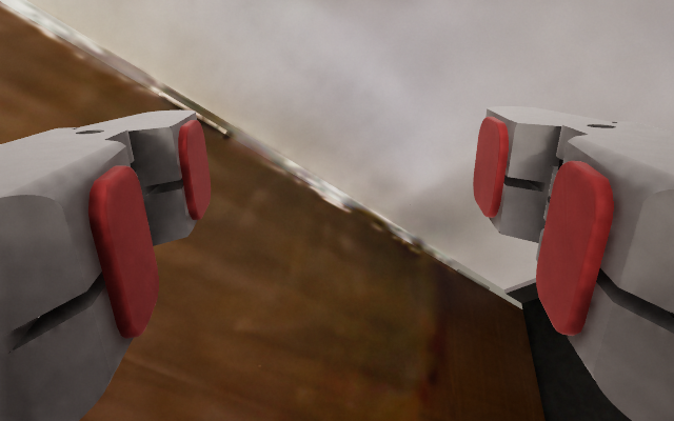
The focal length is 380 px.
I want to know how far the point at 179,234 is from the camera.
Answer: 0.118 m
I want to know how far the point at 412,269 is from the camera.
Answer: 0.878 m
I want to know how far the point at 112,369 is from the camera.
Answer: 0.064 m
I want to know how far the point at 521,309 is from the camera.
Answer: 1.108 m
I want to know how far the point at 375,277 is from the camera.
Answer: 0.791 m
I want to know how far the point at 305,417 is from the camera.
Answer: 0.564 m
